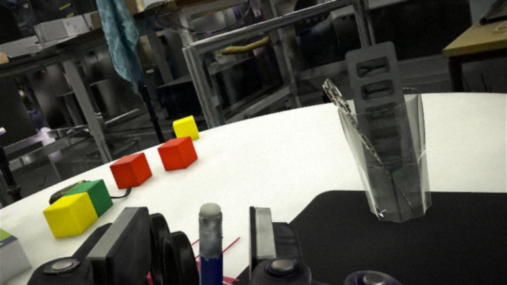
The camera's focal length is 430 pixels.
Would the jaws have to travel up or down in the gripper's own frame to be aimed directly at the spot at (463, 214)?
Move down.
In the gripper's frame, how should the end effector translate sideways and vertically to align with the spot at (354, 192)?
The gripper should go 13.8 cm right and 11.0 cm down.
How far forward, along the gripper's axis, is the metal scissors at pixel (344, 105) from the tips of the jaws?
Looks like 28.3 cm.
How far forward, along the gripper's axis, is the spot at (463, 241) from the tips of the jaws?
Looks like 21.1 cm.
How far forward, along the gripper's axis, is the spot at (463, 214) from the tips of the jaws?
Looks like 25.4 cm.
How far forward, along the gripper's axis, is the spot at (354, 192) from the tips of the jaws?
Looks like 36.0 cm.
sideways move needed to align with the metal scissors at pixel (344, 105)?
Something like 10.4 cm right.
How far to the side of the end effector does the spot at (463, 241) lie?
19.6 cm right, approximately.
